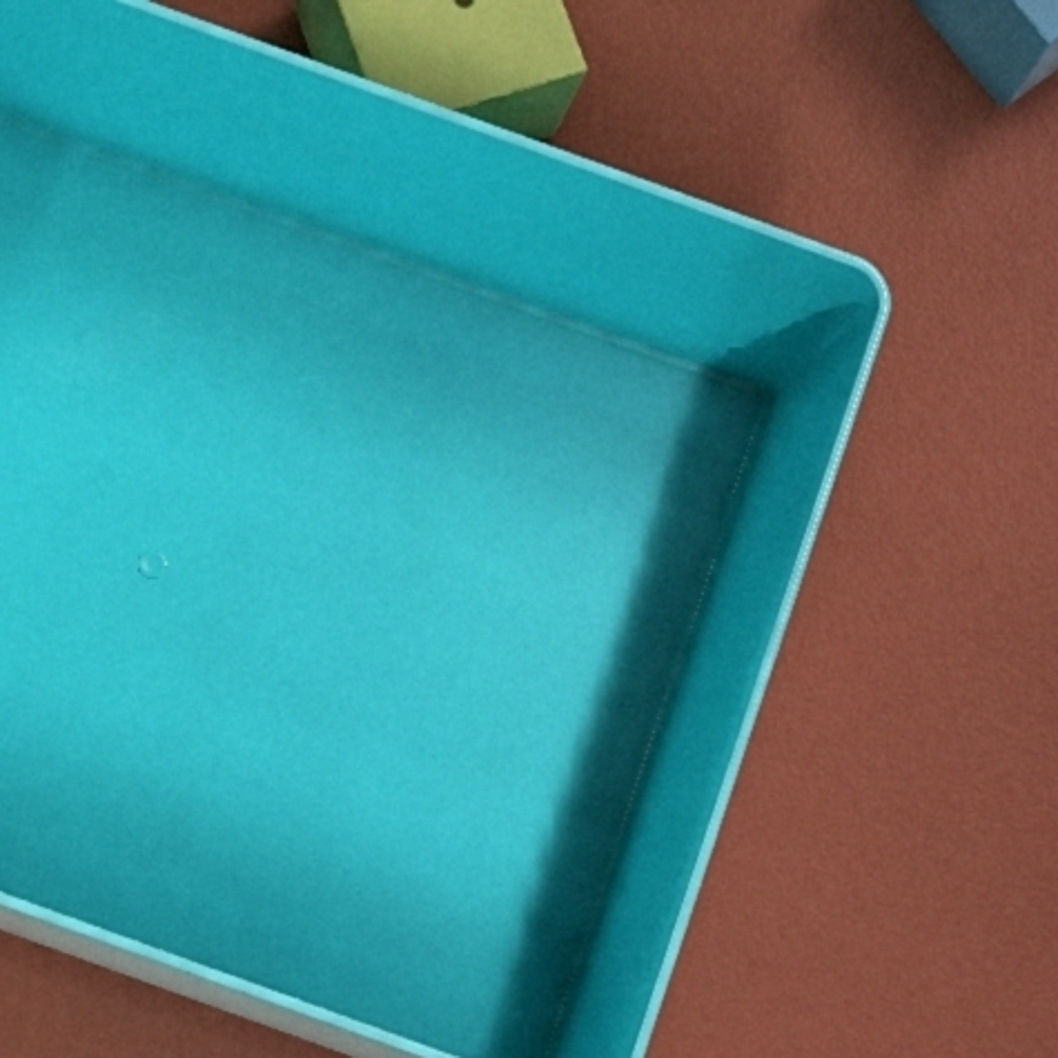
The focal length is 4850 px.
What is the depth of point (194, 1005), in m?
1.341
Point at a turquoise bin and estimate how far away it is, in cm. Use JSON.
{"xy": [83, 517], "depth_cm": 136.4}
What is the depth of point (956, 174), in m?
1.405
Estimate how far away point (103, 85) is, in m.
1.344
